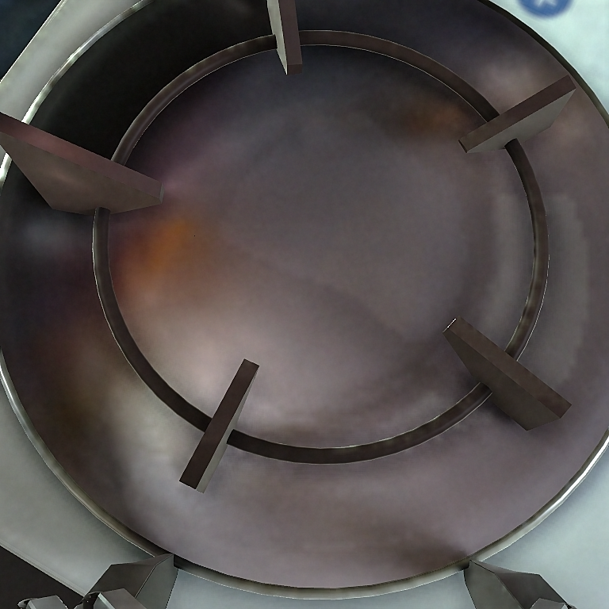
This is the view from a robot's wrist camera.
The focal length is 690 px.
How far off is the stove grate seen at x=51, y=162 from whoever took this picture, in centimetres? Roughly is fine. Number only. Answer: 19
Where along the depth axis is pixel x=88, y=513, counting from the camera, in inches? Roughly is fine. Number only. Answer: 9
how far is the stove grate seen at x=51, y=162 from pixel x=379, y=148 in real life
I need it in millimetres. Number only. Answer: 114
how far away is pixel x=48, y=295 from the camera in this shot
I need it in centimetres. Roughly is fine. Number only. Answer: 23
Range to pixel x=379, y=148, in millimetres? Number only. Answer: 249
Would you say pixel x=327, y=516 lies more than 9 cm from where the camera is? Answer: yes
